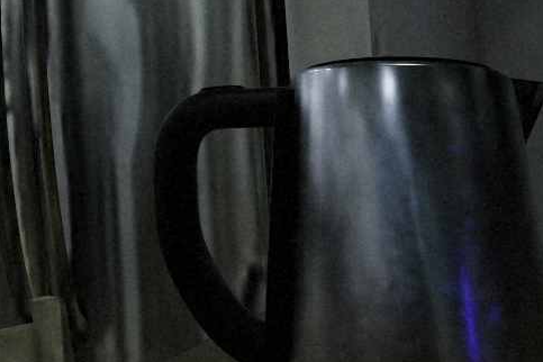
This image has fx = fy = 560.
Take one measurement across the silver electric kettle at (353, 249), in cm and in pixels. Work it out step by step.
Actual size ≈ 17.1 cm
Endpoints: (165, 263), (542, 237)
Apparent size = √((542 − 165)² + (263 − 237)²) = 378 px
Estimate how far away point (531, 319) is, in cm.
22.8
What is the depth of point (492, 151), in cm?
23.1
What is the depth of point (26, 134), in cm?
95.2
